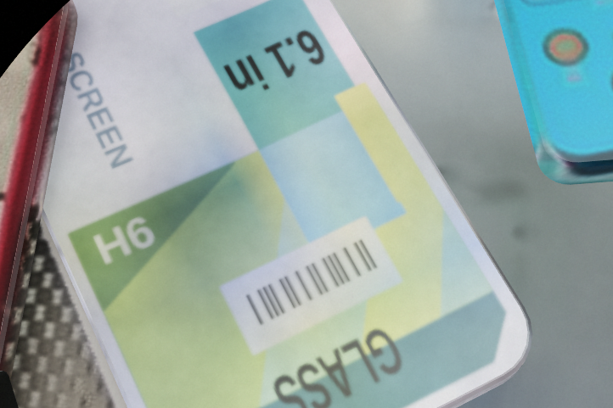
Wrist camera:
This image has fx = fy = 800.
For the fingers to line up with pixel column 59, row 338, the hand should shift 2.8 inches left.
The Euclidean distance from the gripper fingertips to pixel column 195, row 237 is 3.2 inches.
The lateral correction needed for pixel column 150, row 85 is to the left.
